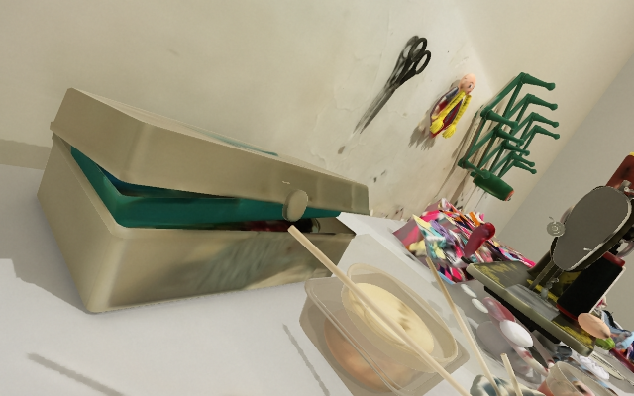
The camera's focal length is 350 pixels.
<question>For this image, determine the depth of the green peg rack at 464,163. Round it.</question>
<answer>The camera is 1.00 m from the green peg rack at 464,163.</answer>
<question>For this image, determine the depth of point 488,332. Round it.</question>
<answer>The camera is 0.49 m from point 488,332.</answer>
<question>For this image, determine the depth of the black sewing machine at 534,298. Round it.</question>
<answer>The camera is 0.57 m from the black sewing machine at 534,298.</answer>
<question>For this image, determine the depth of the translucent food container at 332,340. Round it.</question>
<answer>The camera is 0.28 m from the translucent food container at 332,340.</answer>
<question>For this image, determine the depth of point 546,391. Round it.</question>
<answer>The camera is 0.39 m from point 546,391.</answer>
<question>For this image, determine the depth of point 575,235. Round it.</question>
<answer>The camera is 0.55 m from point 575,235.</answer>
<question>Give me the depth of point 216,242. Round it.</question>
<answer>The camera is 0.25 m from point 216,242.</answer>
